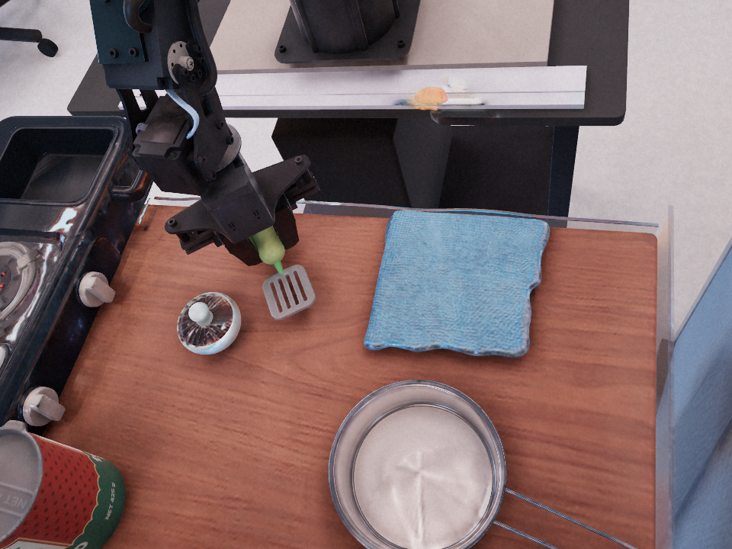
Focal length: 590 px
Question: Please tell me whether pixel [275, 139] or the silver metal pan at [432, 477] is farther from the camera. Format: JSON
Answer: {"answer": "pixel [275, 139]"}

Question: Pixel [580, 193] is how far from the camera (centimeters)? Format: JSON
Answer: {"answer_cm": 124.3}

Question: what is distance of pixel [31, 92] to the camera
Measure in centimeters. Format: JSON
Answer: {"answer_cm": 185.4}

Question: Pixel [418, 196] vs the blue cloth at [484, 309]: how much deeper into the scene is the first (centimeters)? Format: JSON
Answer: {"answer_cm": 54.2}

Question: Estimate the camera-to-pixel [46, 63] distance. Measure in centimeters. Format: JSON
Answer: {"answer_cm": 191.2}

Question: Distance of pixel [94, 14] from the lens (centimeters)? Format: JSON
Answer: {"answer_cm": 26.8}

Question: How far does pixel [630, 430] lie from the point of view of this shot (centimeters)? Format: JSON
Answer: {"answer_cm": 33.7}

